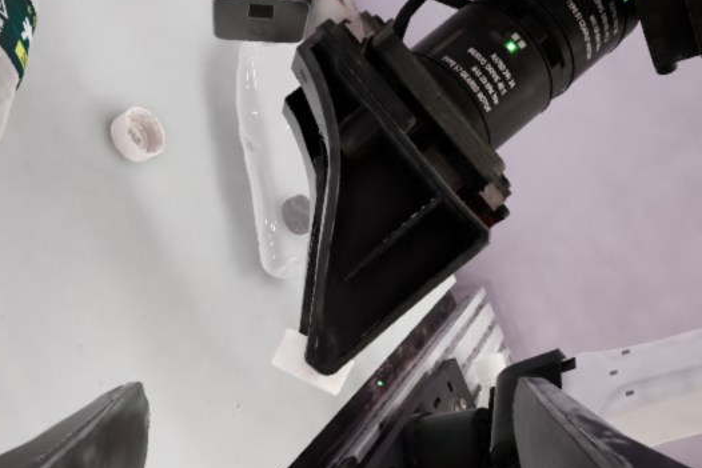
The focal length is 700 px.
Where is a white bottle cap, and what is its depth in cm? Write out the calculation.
Pixel: (135, 139)
Opposite edges: (126, 112), (149, 158)
Size in the image = √((149 − 126)² + (158 − 112)²) = 51 px
True size ≈ 3.0 cm
Depth = focal length × true size ÷ size in the image = 700 × 3.0 ÷ 51 = 41.2 cm
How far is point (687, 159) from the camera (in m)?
0.70
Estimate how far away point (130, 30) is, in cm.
45.4
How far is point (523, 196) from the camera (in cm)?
78.4
